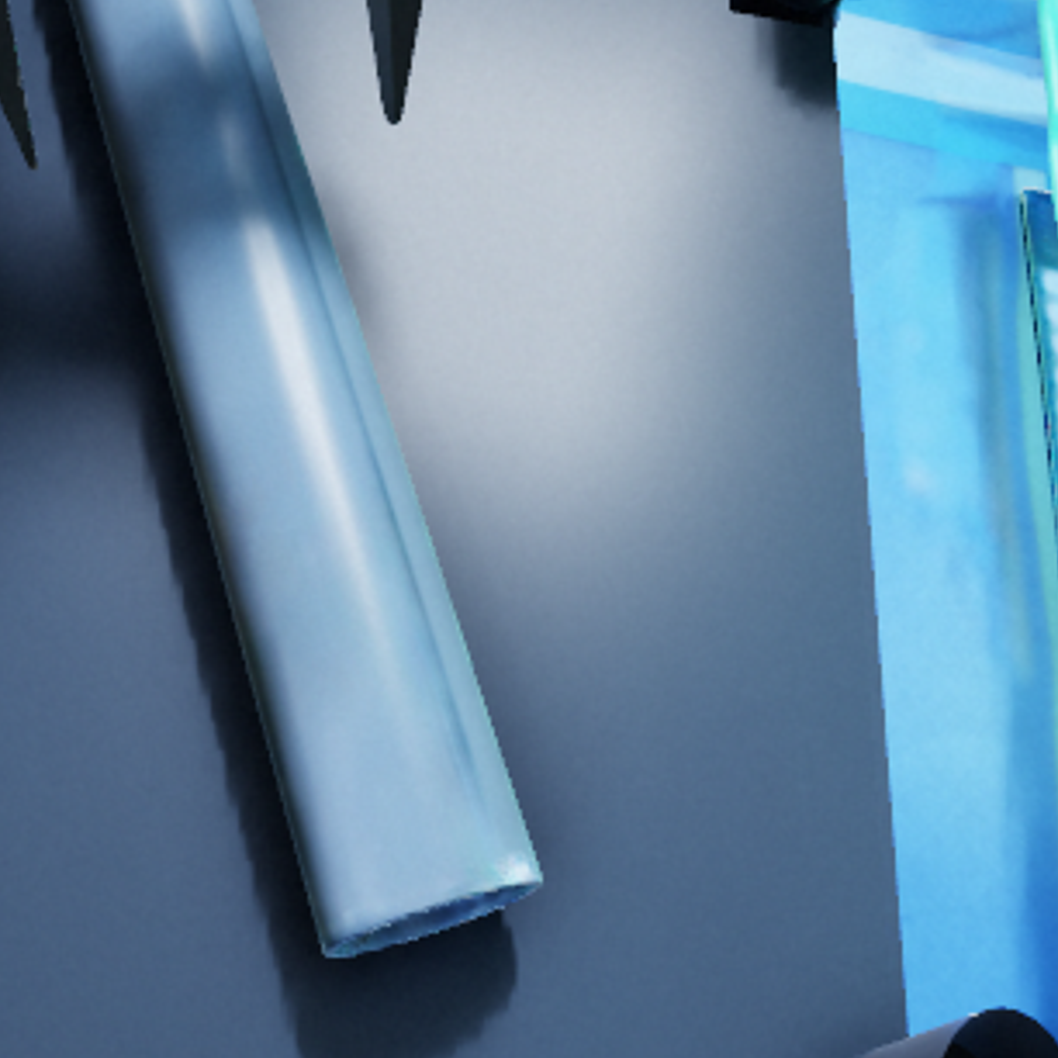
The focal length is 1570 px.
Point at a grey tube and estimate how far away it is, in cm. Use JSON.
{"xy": [378, 765], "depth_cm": 22.6}
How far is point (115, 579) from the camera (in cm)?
25.4
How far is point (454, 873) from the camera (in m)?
0.22
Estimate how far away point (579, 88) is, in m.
0.32
